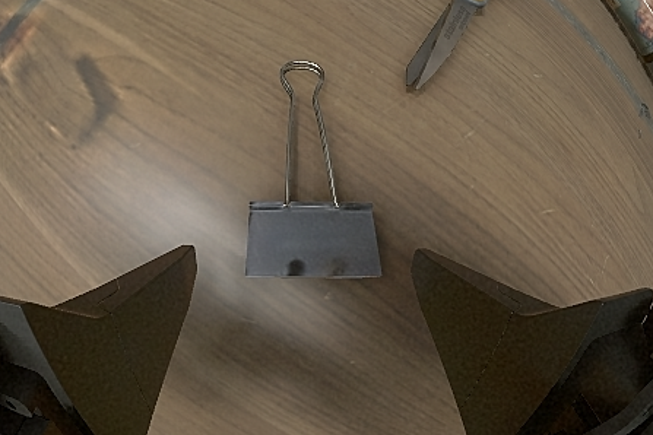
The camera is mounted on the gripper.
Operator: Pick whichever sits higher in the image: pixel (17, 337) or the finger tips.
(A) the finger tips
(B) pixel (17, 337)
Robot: A
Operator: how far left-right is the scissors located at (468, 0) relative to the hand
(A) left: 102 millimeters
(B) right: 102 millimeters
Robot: B
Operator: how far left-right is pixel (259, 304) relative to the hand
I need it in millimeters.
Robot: Left: 19 millimeters.
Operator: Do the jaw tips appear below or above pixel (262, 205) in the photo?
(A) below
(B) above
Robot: A
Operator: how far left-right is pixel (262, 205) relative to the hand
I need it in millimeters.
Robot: Left: 16 millimeters.
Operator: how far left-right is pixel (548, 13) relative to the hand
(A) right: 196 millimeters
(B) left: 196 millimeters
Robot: A
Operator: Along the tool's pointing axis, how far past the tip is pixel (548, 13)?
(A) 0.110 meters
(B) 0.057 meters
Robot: A
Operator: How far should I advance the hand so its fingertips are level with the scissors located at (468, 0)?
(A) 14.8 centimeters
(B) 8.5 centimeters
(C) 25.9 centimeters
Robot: B
